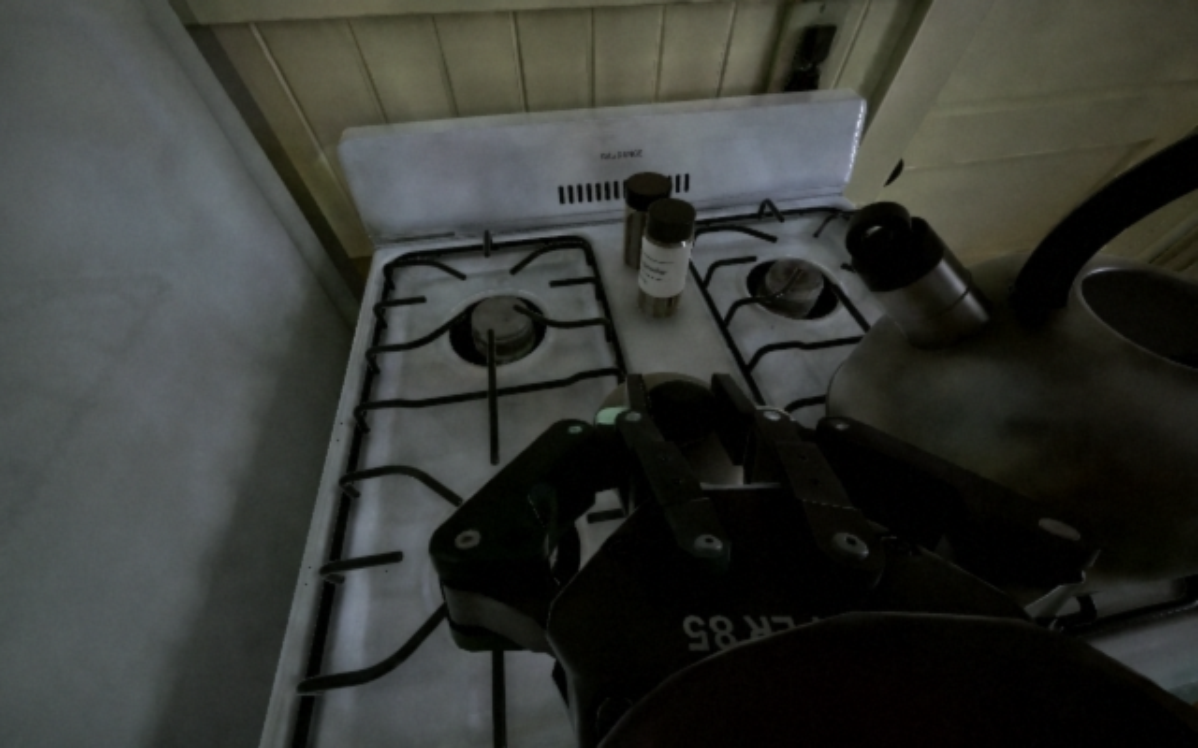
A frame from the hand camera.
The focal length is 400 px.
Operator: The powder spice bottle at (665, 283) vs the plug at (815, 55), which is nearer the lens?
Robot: The powder spice bottle
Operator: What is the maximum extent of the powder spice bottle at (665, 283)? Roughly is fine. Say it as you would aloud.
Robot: Four inches
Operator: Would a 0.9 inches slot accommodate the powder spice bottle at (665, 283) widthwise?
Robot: No
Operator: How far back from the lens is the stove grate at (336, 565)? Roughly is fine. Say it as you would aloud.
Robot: Nine inches
